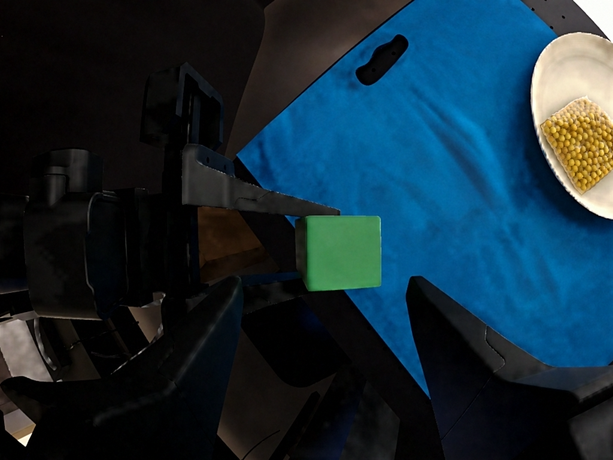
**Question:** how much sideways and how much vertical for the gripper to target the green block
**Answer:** right: 0.4 inches, then up: 0.4 inches

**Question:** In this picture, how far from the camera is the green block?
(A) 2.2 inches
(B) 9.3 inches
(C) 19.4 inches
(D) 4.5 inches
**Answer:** (D) 4.5 inches

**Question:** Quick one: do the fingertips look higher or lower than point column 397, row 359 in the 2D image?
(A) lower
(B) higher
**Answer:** (B) higher

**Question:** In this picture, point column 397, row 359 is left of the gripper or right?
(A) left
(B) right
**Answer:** (B) right

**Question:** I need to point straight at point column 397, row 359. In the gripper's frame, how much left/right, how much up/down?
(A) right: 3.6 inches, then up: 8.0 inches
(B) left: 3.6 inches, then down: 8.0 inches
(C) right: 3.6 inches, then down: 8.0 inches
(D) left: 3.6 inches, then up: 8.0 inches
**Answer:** (C) right: 3.6 inches, then down: 8.0 inches

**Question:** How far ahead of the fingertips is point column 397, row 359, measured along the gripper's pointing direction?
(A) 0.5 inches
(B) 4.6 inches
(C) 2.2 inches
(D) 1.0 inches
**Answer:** (B) 4.6 inches

